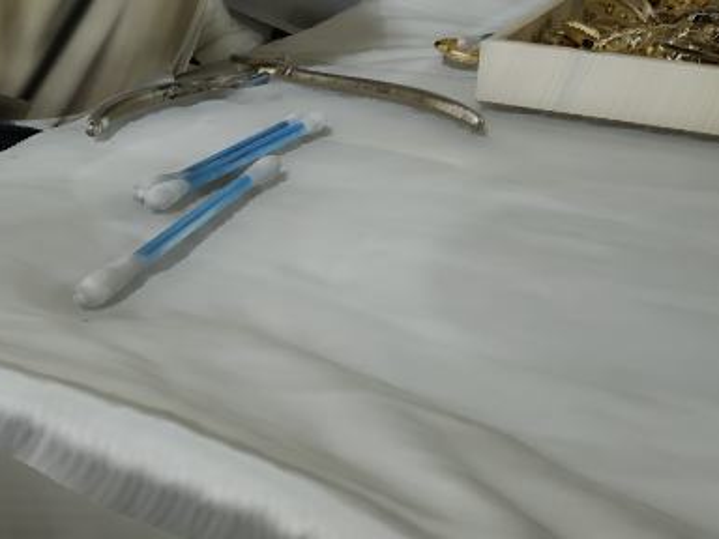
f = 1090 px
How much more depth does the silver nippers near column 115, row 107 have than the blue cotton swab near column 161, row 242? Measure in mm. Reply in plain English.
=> By about 77 mm.
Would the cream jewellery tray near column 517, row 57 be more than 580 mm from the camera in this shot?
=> No.
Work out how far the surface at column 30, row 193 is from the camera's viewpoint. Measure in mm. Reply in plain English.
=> Somewhere near 222 mm.
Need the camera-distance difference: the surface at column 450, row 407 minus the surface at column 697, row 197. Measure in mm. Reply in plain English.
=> Estimated -85 mm.
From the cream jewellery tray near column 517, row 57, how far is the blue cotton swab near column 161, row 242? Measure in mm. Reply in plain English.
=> I get 136 mm.
